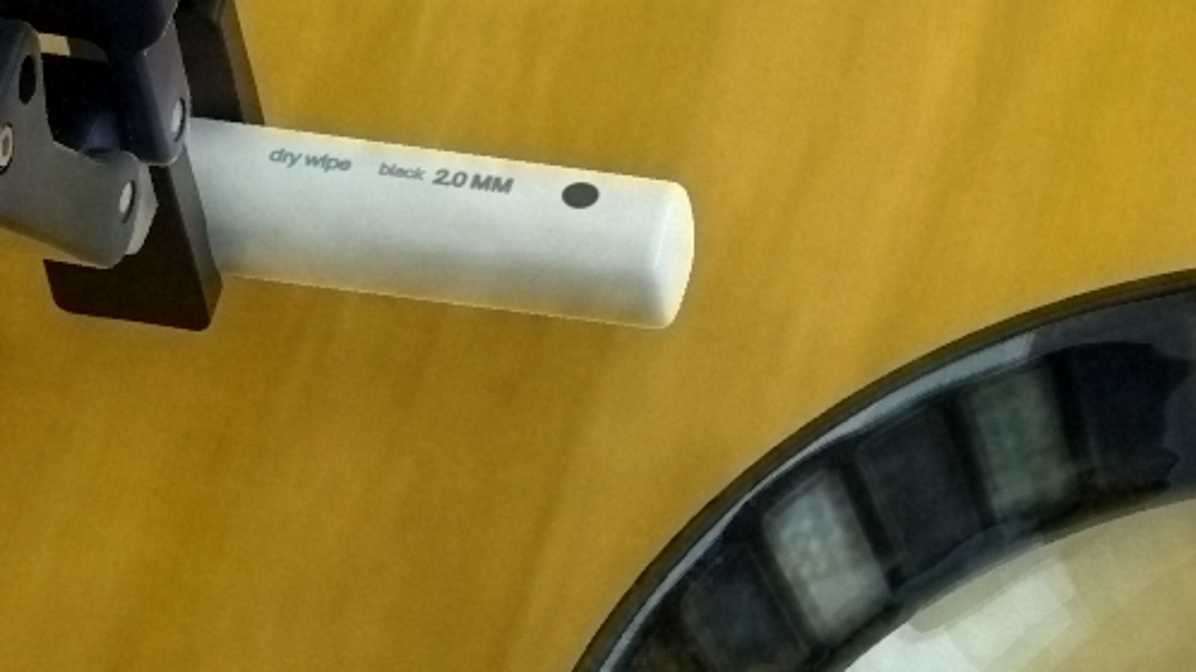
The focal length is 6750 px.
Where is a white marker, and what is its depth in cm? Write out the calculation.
Location: (286, 226)
Endpoints: (425, 299), (445, 151)
Apparent size = sqrt((445 - 425)^2 + (299 - 151)^2) = 149 px
Actual size ≈ 1.9 cm
Depth = focal length * actual size / apparent size = 6750 * 1.9 / 149 = 86.1 cm
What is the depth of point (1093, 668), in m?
0.84
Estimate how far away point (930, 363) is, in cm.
81.5
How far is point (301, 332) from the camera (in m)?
0.90
